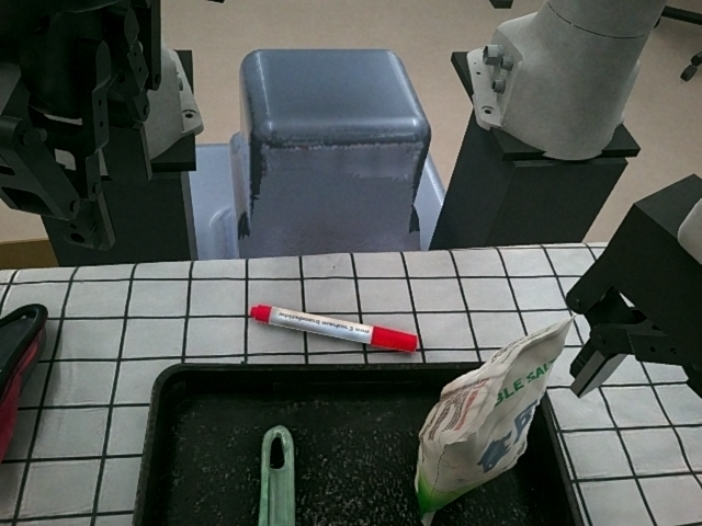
Operator: What is the distance between the camera and the green hand brush at [283, 500]? Answer in millimetres.
Robot: around 400 millimetres
Operator: Which one is closer to the lens, the white bag at [482, 435] or the spot at pixel [82, 202], in this image?
Robot: the spot at pixel [82, 202]
Operator: From the camera, how far is the spot at pixel [70, 6]? Answer in millimetres.
Robot: around 201 millimetres
